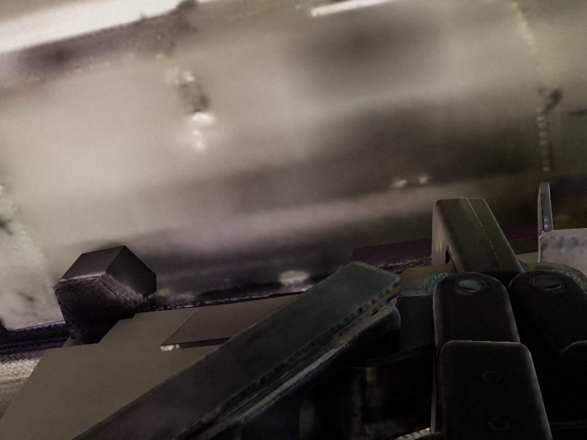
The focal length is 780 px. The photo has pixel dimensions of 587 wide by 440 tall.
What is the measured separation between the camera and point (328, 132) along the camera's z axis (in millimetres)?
276

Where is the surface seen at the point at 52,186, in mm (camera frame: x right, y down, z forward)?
(-94, -13, 308)

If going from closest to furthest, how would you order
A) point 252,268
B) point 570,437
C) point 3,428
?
point 570,437 < point 3,428 < point 252,268

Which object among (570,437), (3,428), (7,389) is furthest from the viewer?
(7,389)

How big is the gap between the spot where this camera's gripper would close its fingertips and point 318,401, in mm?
65

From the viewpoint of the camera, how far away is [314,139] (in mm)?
278

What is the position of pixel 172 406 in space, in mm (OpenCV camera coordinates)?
(-14, 22, 93)

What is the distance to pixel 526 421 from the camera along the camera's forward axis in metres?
0.087

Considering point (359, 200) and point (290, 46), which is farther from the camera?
point (359, 200)

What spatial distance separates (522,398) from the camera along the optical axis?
9.0cm

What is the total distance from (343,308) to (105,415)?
16.2 centimetres

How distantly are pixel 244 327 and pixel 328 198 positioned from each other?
77mm

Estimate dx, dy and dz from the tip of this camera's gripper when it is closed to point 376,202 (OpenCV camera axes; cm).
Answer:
(-0.5, -1.0, 11.6)

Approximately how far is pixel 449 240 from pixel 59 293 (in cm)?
19.3

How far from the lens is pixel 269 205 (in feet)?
0.964

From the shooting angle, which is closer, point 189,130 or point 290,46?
point 290,46

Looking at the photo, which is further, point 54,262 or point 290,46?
point 54,262

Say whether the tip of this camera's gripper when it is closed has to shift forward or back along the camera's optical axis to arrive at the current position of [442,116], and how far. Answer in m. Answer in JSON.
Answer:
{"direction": "forward", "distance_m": 0.096}

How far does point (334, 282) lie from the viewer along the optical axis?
4.65 inches

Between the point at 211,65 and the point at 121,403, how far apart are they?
118 mm

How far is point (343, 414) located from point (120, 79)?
0.193 meters

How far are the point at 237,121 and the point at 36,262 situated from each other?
0.363ft

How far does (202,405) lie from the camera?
0.306 feet

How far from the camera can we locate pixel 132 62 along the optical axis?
0.910 feet

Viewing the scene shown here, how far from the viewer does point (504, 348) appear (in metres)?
0.100

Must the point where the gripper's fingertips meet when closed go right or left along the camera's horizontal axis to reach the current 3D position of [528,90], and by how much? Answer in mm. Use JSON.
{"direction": "right", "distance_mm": 43}

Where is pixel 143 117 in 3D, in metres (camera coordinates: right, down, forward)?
(-0.055, -0.038, 0.287)
